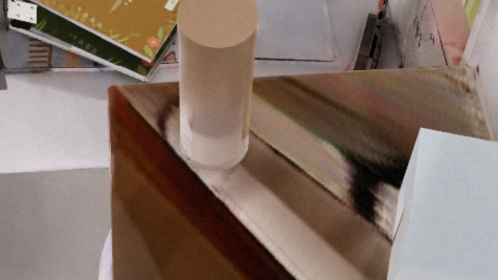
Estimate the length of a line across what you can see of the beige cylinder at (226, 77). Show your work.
Actual span ≈ 7.0 cm
Edges: (178, 77), (253, 77)
Span in pixels = 253 - 178 = 75 px
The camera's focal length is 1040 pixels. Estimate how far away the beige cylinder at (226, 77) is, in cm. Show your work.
Distance from the camera = focal length · actual span / span in pixels = 1040 · 7.0 / 75 = 97.1 cm
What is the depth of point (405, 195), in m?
0.997
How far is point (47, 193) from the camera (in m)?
2.143
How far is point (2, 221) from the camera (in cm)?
210.0
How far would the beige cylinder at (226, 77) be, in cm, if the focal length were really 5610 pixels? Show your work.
Distance from the camera = focal length · actual span / span in pixels = 5610 · 7.0 / 75 = 523.6 cm
